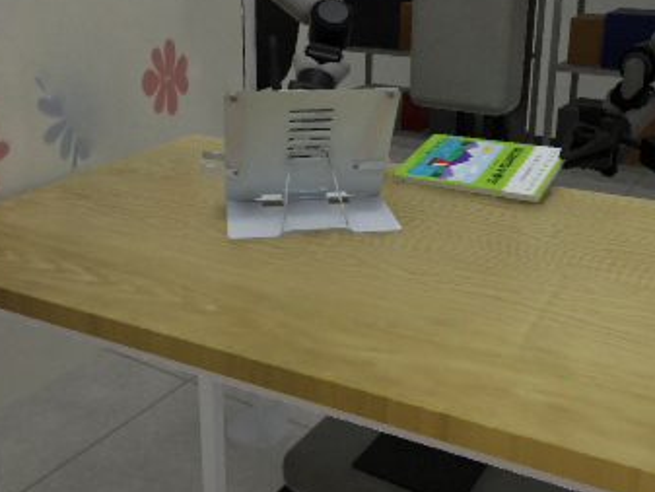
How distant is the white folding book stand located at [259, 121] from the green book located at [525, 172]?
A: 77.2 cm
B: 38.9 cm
B
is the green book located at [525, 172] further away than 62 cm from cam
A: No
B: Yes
B
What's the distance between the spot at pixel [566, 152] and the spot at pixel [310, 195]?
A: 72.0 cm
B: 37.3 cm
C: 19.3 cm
B
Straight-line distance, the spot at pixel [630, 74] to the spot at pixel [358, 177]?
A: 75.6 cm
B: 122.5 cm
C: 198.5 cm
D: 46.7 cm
D
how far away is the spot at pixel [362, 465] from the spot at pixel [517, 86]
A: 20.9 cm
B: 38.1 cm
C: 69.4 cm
C
